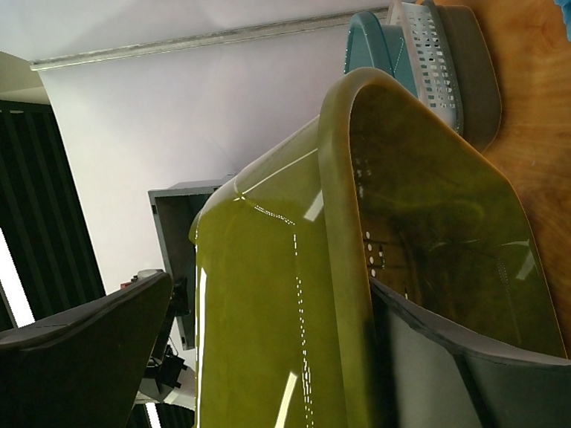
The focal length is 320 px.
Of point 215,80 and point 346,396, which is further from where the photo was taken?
point 215,80

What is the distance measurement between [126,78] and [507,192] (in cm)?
87.6

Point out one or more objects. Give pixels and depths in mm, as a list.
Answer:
- dark grey container [476,97]: 414 mm

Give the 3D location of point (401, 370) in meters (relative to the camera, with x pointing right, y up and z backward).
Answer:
(0.036, -0.048, -0.099)

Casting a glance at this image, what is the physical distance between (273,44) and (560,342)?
773 millimetres

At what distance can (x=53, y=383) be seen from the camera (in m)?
0.075

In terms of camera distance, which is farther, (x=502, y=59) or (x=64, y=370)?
(x=502, y=59)

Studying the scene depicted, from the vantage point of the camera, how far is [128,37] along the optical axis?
74.8 centimetres

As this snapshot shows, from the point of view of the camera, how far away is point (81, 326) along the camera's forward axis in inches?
3.38

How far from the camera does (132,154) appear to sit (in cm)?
89.8

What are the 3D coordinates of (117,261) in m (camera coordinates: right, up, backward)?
(-0.511, -0.144, -0.988)

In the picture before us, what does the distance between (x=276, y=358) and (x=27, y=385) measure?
10.4 centimetres

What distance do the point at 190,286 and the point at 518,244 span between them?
2.245 ft

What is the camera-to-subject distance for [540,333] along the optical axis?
0.361m

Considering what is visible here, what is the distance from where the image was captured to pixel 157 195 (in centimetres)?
66.0

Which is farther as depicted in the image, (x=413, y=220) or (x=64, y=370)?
(x=413, y=220)

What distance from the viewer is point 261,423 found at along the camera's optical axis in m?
0.155

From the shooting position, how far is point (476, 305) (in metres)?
0.405
